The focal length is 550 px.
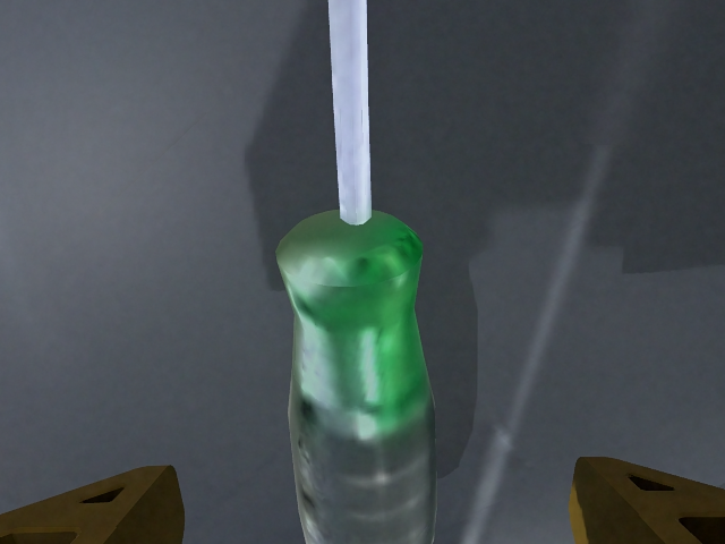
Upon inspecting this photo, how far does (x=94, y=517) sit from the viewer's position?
72 mm

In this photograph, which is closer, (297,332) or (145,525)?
(145,525)

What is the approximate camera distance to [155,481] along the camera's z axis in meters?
0.083

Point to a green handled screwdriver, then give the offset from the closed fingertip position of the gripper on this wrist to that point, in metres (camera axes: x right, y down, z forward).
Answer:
(344, 269), offset (-0.005, -0.035, -0.002)

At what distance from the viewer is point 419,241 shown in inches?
3.98

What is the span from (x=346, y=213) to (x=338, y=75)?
0.91 inches

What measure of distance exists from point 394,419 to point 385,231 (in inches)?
1.44

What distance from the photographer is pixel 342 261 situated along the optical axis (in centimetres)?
9.2

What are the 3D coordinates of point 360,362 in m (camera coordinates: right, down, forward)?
(0.000, 0.016, 0.100)

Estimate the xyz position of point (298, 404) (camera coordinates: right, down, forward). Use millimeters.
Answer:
(-13, 27, 112)

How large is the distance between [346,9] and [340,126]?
0.056 ft

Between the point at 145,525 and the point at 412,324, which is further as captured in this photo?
the point at 412,324

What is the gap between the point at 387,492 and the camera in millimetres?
113

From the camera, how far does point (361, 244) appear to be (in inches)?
3.80

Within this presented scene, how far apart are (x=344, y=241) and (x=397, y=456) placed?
0.045 metres

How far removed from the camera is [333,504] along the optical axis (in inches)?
4.54

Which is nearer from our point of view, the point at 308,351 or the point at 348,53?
the point at 348,53

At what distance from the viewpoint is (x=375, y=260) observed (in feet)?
0.302
